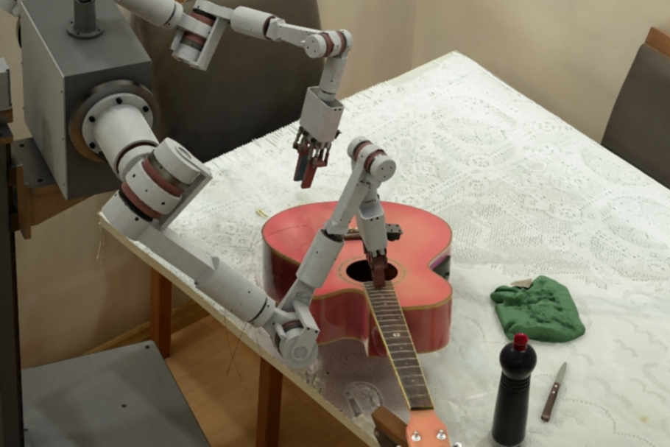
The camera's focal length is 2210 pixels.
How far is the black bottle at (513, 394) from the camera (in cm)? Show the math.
True size ≈ 5.8 cm
Edges: (497, 393), (529, 396)
Apparent size = √((529 − 497)² + (396 − 393)²) = 32 px
Distance = focal length × true size / apparent size = 2210 × 5.8 / 32 = 400.6 cm
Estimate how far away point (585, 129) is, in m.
5.267
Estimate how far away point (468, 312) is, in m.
4.440
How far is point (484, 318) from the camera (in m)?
4.428
